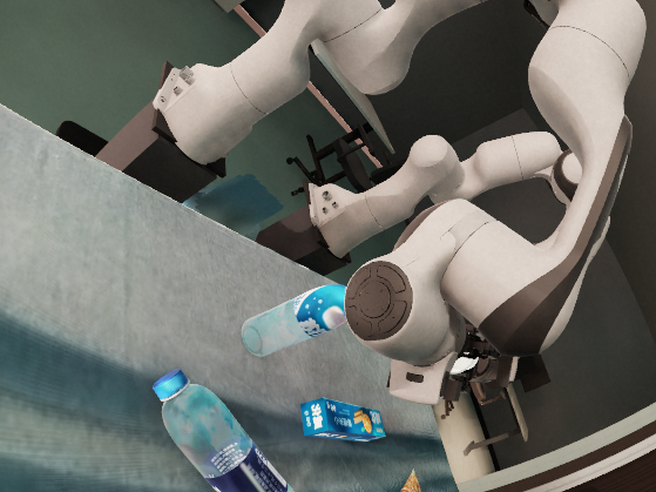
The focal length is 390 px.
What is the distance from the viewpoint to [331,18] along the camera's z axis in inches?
19.07

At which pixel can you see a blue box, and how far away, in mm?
[329, 419], 548 mm

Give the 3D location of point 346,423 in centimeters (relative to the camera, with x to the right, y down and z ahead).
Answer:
(2.9, 28.7, 58.6)

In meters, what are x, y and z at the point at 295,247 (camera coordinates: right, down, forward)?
(-0.084, 0.003, 0.999)

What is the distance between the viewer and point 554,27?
31.6 centimetres

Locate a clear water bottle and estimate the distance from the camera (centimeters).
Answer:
(224,463), 33.1 centimeters

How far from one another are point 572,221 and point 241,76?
1.608 ft

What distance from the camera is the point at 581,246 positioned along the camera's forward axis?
0.281 m

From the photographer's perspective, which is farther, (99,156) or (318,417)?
(99,156)

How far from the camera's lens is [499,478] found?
1511mm

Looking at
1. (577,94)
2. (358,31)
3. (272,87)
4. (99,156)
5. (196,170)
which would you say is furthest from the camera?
(99,156)

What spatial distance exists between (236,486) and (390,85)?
57.1 centimetres

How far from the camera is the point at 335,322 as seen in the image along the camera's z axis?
0.492 meters

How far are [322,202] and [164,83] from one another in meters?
0.523

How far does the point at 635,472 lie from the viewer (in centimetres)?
81.5

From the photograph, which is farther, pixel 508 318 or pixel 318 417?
pixel 318 417

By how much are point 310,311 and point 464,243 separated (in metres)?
0.230

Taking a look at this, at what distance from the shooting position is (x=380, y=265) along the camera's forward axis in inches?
13.10

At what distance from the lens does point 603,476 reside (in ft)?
2.950
